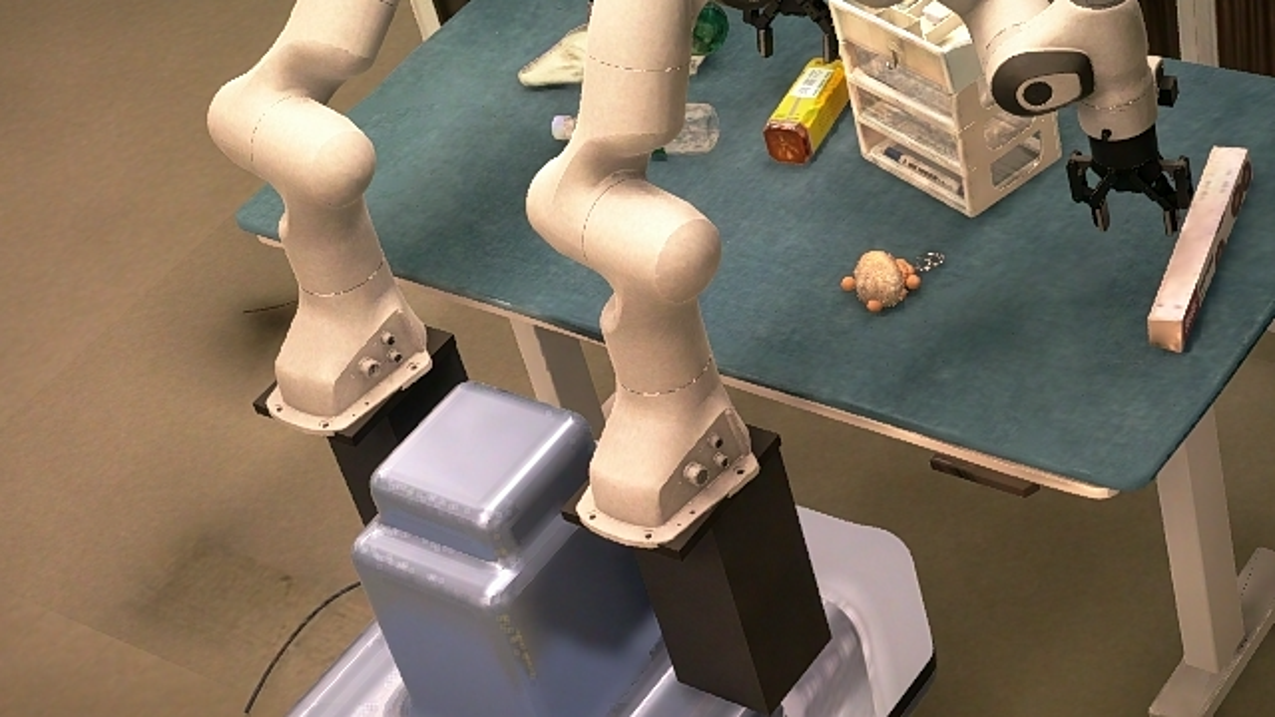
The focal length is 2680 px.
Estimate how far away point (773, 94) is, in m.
3.61
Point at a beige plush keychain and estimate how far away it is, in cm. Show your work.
Position in the image: (875, 291)
Endpoints: (870, 250), (911, 288)
Size in pixels = √((911 − 870)² + (288 − 250)²) = 56 px
True size ≈ 6.8 cm
Depth = focal length × true size / size in pixels = 2680 × 6.8 / 56 = 325.4 cm
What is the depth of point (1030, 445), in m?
2.97
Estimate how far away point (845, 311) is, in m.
3.22
